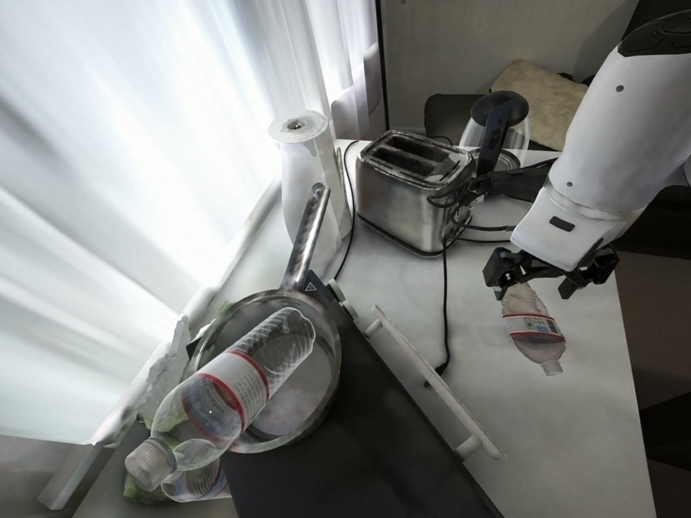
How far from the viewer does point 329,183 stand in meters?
0.594

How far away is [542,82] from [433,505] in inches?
74.42

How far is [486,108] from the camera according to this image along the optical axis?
615mm

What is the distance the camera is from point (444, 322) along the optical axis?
578mm

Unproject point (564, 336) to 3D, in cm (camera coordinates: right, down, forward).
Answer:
(38.7, 13.7, 52.9)

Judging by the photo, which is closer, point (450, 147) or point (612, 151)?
point (612, 151)

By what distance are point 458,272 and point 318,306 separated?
420 mm

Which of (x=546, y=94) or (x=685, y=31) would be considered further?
(x=546, y=94)

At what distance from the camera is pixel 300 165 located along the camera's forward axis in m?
0.549

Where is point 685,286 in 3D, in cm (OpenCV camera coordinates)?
(144.7, 11.8, 127.8)

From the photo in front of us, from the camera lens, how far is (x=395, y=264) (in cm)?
67.5

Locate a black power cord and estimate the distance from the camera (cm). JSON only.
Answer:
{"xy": [441, 368], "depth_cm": 51.5}

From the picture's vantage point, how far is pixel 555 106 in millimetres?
1365

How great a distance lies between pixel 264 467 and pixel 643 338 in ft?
5.055

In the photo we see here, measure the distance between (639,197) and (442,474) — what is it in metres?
0.306

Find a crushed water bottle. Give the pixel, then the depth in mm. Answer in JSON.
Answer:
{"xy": [530, 334], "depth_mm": 495}

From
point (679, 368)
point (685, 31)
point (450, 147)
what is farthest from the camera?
point (679, 368)

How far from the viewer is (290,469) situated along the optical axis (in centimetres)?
30.1

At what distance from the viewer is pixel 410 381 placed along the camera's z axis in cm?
52.4
